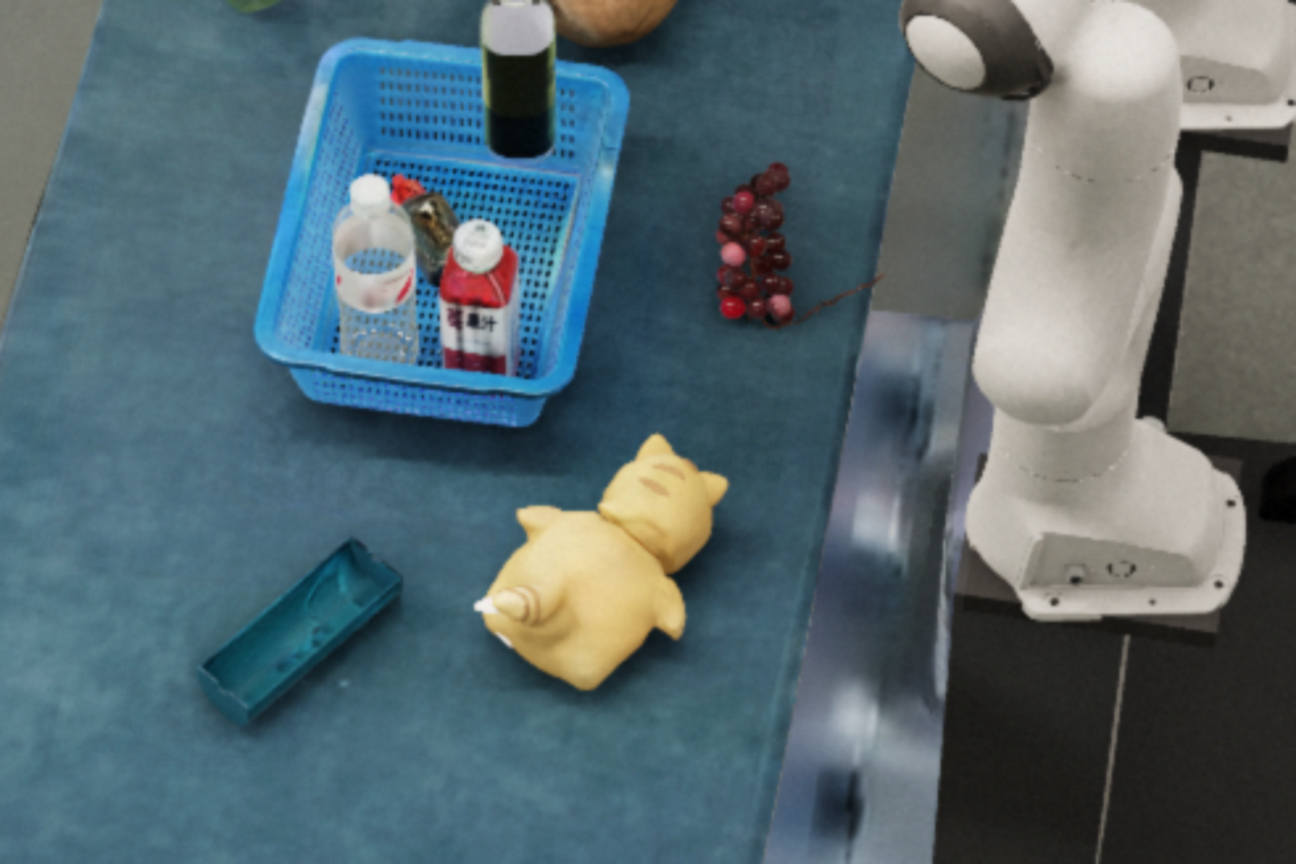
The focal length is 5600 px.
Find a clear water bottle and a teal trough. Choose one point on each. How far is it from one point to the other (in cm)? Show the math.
Clear water bottle: pixel (385, 291), depth ~ 452.8 cm
Teal trough: pixel (264, 649), depth ~ 447.8 cm
Difference in the image plane ~ 30.2 cm
Depth difference = 452.8 - 447.8 = 5.0 cm
Total distance = sqrt(difference in the image plane**2 + depth difference**2) = sqrt(30.2**2 + 5.0**2) = 30.6 cm
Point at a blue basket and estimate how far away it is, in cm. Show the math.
Location: (601, 106)
Edge pixels: (401, 413), (475, 48)
Size in pixels = sqrt((475 - 401)**2 + (413 - 48)**2) = 372 px
Real size ~ 32.4 cm
Distance from the camera = focal length * real size / size in pixels = 5600 * 32.4 / 372 = 487.7 cm
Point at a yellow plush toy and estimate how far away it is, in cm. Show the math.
Location: (575, 615)
Edge pixels: (553, 673), (661, 437)
Size in pixels = sqrt((661 - 553)**2 + (673 - 437)**2) = 260 px
Real size ~ 21.4 cm
Distance from the camera = focal length * real size / size in pixels = 5600 * 21.4 / 260 = 460.9 cm
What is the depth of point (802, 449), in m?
4.59
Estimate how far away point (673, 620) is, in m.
4.44
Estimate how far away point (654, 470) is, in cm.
446.8
